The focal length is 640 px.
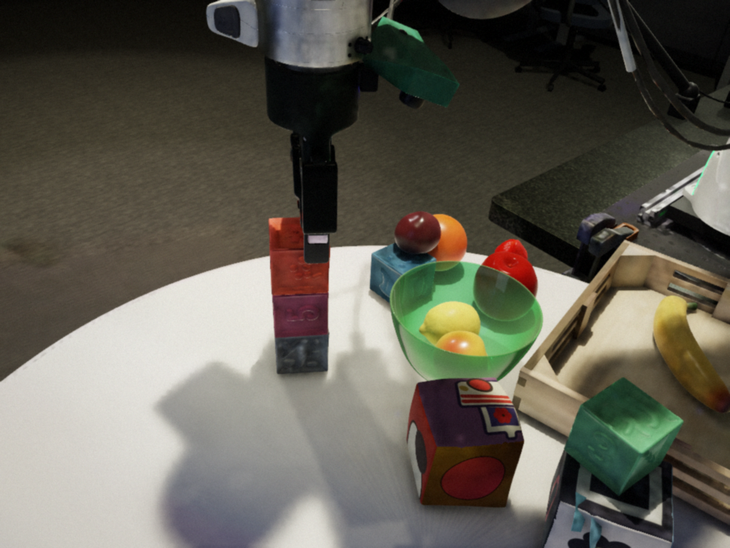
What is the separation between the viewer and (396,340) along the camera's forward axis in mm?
718

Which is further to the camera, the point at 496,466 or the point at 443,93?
the point at 496,466

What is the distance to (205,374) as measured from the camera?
2.176 ft

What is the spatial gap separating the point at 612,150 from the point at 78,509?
107.9 centimetres

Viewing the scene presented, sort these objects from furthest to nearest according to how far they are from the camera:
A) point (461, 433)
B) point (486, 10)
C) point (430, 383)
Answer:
point (430, 383) → point (461, 433) → point (486, 10)

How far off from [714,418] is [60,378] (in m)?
0.664

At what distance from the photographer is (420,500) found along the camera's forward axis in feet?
1.791

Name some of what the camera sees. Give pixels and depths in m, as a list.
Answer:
- pink block (296, 312): 0.621 m
- grey block (316, 348): 0.655 m
- green block (608, 438): 0.469 m
- banana (686, 355): 0.667 m
- picture block (460, 432): 0.517 m

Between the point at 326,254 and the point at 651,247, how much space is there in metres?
0.599

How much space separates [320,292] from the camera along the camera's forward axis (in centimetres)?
60.6

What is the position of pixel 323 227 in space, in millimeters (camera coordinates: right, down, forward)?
(-33, -36, 503)

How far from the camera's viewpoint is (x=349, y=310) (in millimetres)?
756

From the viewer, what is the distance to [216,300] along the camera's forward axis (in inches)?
29.83

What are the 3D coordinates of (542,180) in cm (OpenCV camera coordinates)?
(30.9, -16.3, 111.4)

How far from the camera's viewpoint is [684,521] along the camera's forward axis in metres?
0.554

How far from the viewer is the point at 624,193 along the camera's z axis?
3.580 ft

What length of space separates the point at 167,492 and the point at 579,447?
346 millimetres

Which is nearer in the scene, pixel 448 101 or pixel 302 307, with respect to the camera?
pixel 448 101
